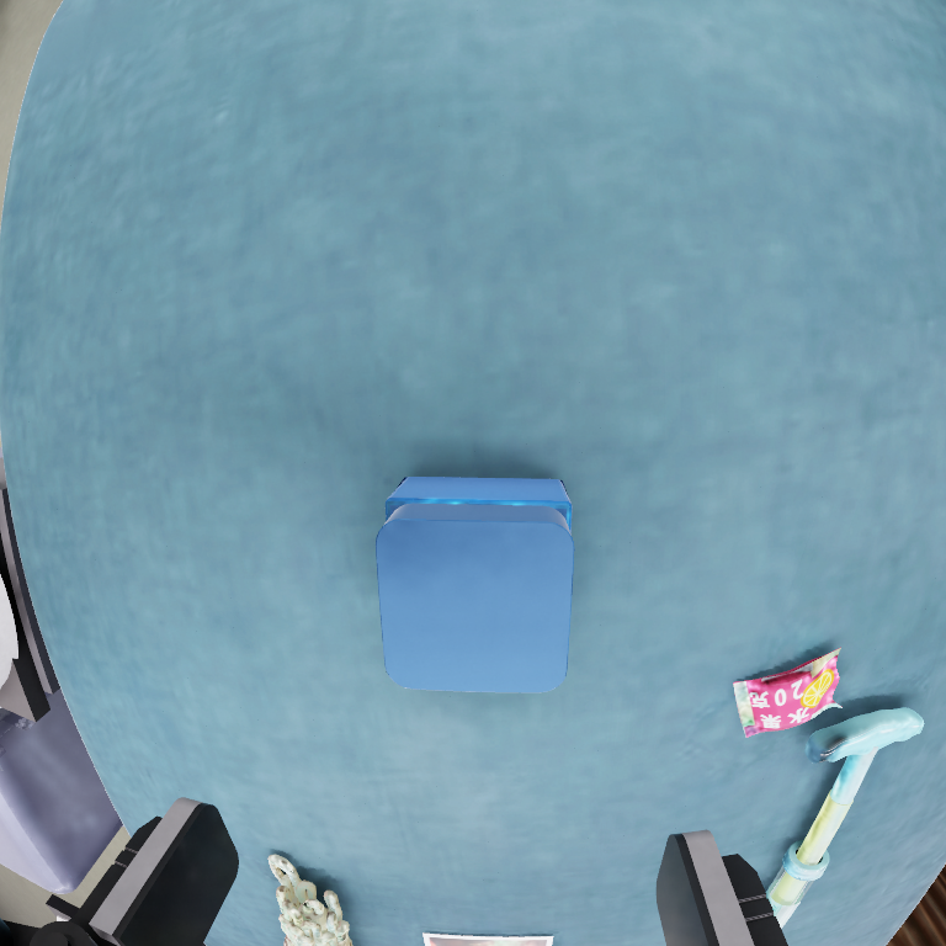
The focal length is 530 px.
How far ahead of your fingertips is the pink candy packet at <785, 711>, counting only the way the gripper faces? ~127 millimetres
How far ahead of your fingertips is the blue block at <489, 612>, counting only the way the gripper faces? ~81 millimetres
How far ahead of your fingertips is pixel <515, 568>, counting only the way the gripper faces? ~81 millimetres
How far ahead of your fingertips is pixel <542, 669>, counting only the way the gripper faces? ~81 millimetres
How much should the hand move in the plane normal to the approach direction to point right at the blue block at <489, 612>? Right by 7 millimetres, then up by 13 millimetres
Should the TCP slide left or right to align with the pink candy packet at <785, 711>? Right
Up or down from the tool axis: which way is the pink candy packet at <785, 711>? Down
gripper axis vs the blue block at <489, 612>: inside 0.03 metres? Yep
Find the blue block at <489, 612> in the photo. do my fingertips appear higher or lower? Lower
